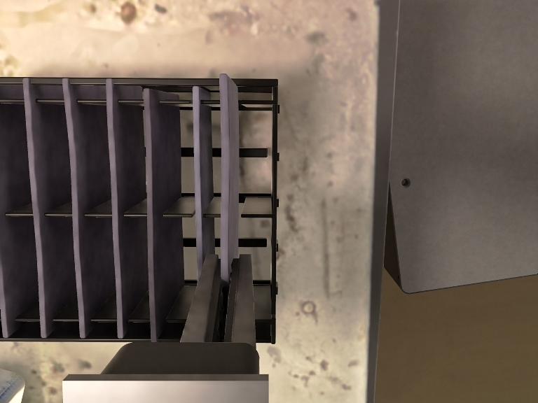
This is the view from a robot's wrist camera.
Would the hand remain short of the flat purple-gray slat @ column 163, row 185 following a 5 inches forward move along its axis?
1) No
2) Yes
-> 1
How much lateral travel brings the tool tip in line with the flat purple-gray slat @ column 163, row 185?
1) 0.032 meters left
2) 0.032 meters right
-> 1
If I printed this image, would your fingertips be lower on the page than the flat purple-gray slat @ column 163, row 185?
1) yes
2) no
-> 1
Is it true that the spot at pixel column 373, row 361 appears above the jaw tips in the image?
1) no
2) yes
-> 1
